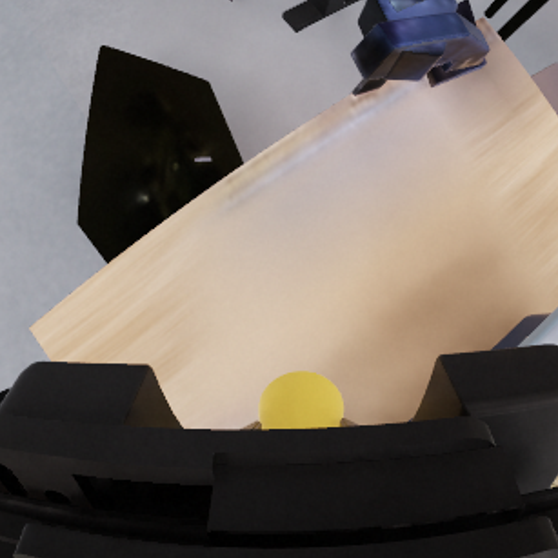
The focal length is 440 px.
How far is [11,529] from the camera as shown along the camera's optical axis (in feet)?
0.12

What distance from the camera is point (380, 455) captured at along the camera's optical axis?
40mm

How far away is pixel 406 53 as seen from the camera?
7.79 inches

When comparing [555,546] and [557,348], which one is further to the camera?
[557,348]

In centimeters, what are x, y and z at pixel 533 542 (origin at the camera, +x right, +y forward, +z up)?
(2.1, 2.8, -2.2)

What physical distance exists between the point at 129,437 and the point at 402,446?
2.7cm

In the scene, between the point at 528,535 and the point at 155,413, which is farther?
the point at 155,413

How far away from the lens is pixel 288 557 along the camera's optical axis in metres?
0.03

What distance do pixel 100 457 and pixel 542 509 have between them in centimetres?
4.7

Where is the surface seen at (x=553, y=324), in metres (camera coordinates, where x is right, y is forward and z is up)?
(0.134, 0.187, -0.023)

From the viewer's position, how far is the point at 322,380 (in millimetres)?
159

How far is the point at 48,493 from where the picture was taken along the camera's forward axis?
0.04 m

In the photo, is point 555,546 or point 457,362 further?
point 457,362

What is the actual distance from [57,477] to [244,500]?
22 millimetres

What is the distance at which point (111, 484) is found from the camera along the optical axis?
1.75 inches

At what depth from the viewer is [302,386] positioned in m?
0.15
